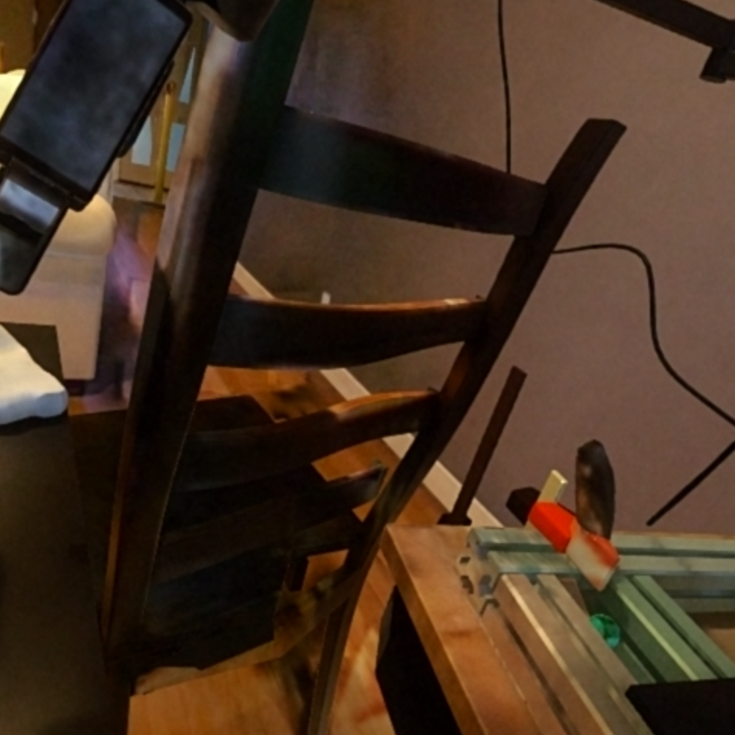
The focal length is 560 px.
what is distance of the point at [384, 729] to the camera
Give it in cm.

104.1 cm

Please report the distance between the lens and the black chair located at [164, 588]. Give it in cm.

64.5 cm

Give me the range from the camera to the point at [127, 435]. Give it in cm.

41.8 cm

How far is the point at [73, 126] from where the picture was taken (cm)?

14.8 cm

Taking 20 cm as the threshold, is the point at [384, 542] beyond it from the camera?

yes

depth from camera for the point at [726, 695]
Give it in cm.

26.9 cm

